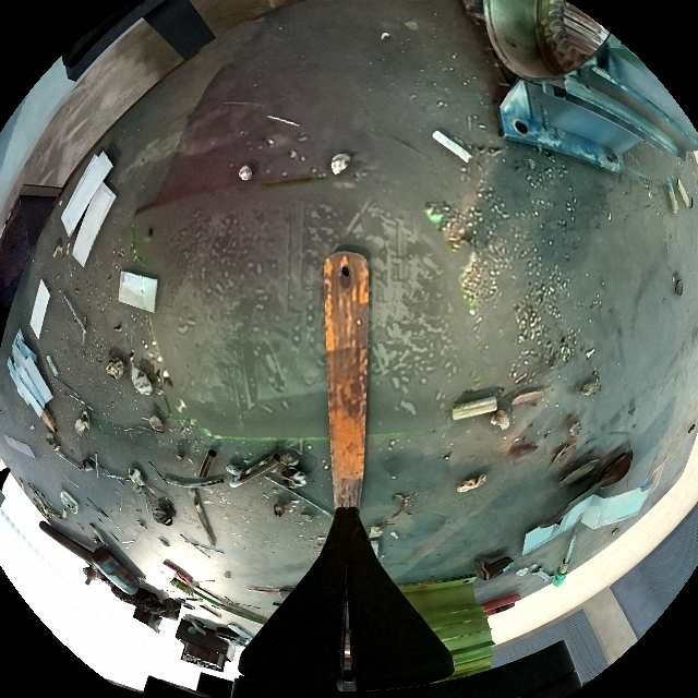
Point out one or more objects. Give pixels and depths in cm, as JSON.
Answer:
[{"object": "folded packaging", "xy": [625, 507], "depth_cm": 17.0}, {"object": "loose paper strip", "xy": [72, 212], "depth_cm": 11.5}, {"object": "rusty orange blade", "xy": [345, 353], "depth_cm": 14.9}, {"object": "off-white square tile", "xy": [137, 289], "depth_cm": 13.7}]

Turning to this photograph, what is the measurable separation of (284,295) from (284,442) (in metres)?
0.09

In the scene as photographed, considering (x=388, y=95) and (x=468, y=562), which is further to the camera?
(x=468, y=562)

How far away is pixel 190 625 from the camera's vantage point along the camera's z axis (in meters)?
0.35

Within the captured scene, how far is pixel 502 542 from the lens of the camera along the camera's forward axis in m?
0.22

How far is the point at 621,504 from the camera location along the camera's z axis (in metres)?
0.17

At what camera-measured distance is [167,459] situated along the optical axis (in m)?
0.18

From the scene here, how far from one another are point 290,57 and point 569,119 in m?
0.17

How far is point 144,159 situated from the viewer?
0.11 metres

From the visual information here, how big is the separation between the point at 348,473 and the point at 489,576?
22.2cm

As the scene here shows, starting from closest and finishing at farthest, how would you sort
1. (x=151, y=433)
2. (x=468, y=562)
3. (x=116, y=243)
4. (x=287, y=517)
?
(x=116, y=243), (x=151, y=433), (x=287, y=517), (x=468, y=562)

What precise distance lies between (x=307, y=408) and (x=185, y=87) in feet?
0.71

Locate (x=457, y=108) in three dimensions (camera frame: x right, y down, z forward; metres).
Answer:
(0.059, -0.132, 0.107)

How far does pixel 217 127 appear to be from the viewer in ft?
0.36

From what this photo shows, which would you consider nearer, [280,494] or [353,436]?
[353,436]

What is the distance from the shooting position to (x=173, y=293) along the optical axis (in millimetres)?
141

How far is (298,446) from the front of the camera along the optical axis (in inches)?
6.73

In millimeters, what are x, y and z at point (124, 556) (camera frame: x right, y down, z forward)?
(-357, 331, 260)
